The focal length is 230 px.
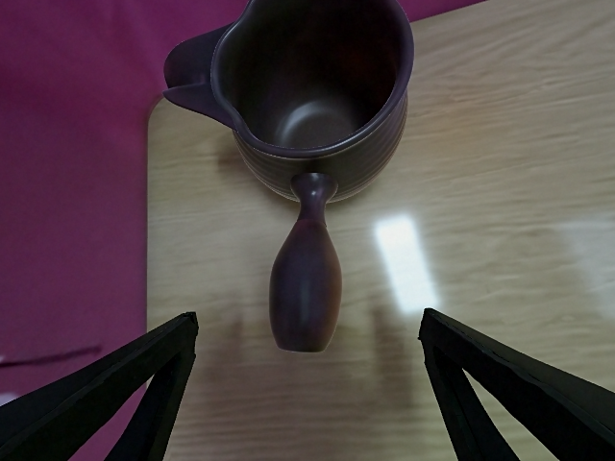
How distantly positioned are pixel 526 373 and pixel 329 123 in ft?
0.594

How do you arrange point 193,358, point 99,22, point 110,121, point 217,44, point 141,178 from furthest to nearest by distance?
1. point 141,178
2. point 110,121
3. point 99,22
4. point 217,44
5. point 193,358

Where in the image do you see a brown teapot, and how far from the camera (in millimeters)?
(330,91), 182 millimeters

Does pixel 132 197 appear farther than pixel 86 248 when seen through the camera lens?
Yes

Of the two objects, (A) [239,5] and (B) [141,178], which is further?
(B) [141,178]

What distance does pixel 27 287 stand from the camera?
0.398 feet

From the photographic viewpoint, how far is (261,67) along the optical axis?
0.152 m

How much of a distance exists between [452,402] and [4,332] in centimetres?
19.6

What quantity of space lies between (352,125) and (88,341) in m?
0.236

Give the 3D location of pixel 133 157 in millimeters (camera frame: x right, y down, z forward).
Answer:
(-153, -65, 203)

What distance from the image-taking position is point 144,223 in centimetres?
20.8

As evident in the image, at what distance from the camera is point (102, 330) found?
15.8 centimetres

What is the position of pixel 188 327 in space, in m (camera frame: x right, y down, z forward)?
(-0.045, 0.036, 0.087)

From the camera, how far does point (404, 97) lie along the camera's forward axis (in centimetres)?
11.6

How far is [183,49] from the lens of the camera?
0.117m

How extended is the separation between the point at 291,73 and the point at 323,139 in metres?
0.051

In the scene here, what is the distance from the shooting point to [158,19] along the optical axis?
0.529ft

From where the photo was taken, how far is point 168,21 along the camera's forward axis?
164 mm
